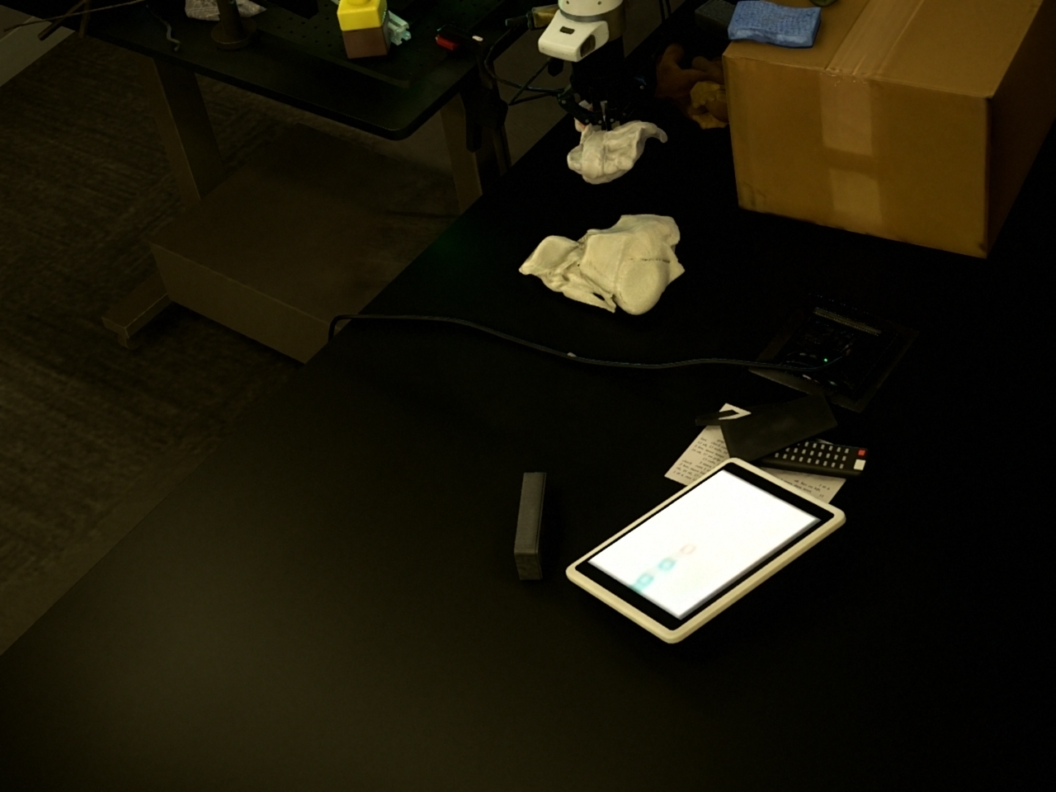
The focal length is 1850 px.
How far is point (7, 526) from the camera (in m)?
3.388
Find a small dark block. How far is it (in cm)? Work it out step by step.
Pixel: (537, 509)
Edges: (527, 579), (539, 472)
Size in pixels = √((539 - 527)² + (579 - 472)²) = 108 px
Physical size ≈ 13.4 cm
Distance = focal length · physical size / size in pixels = 1850 · 13.4 / 108 = 229.5 cm
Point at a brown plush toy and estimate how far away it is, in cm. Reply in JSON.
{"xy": [702, 107], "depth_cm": 270.9}
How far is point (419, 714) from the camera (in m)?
2.055
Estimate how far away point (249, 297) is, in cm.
337.1
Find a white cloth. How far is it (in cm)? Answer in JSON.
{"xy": [616, 266], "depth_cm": 245.6}
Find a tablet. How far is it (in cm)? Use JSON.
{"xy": [775, 523], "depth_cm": 209.7}
